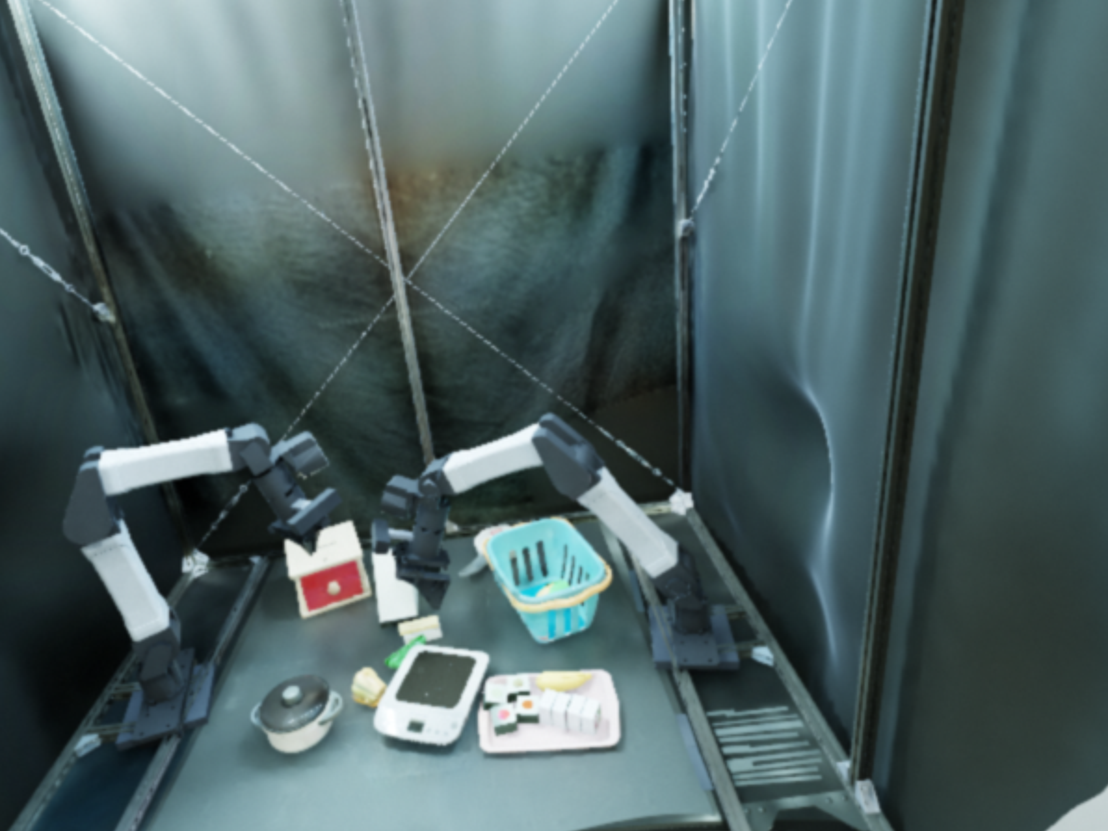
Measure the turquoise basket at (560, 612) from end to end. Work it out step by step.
Real size ≈ 24.0 cm
Edges: (519, 524), (587, 626)
Size in the image = √((587 − 519)² + (626 − 524)²) = 123 px
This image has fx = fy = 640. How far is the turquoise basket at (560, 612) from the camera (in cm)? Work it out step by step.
Depth = focal length × real size ÷ size in the image = 640 × 24.0 ÷ 123 = 124.9 cm
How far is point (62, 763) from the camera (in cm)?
102.8
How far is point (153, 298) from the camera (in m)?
1.317
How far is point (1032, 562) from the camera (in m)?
0.604
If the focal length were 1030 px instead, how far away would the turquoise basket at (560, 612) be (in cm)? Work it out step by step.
Depth = focal length × real size ÷ size in the image = 1030 × 24.0 ÷ 123 = 201.0 cm
